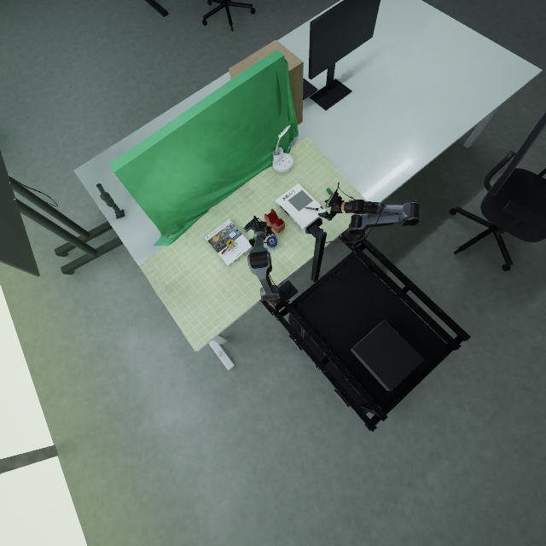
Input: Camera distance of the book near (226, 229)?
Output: 6.0 feet
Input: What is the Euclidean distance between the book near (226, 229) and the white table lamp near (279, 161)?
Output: 1.8 feet
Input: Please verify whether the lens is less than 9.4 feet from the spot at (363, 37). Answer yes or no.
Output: Yes
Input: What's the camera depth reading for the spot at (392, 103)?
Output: 6.8 feet
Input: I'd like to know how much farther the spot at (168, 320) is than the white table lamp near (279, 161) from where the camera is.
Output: 1.7 feet
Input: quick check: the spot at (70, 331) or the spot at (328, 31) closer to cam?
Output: The spot at (328, 31)
